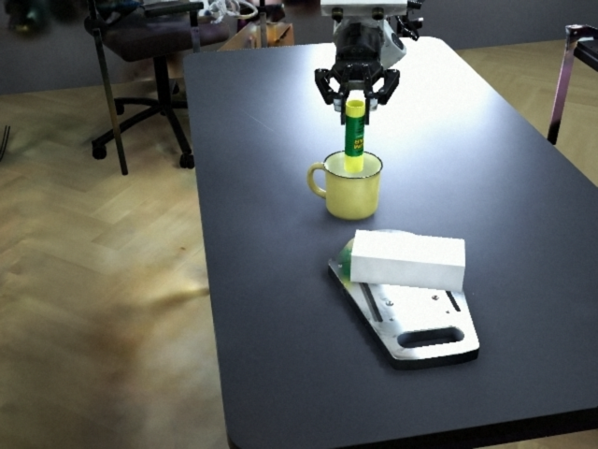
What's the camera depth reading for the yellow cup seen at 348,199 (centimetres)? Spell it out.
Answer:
One hundred thirteen centimetres
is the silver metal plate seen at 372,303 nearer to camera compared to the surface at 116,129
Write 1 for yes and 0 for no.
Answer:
1
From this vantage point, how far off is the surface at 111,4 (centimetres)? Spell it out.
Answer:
Two hundred sixty-eight centimetres
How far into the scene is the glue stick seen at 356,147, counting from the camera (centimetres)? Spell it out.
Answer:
One hundred eleven centimetres
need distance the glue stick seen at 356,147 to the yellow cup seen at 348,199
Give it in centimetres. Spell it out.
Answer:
Nine centimetres
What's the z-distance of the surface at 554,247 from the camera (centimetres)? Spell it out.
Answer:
One hundred nine centimetres
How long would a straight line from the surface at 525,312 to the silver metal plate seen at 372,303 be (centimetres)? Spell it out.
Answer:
Twenty-one centimetres
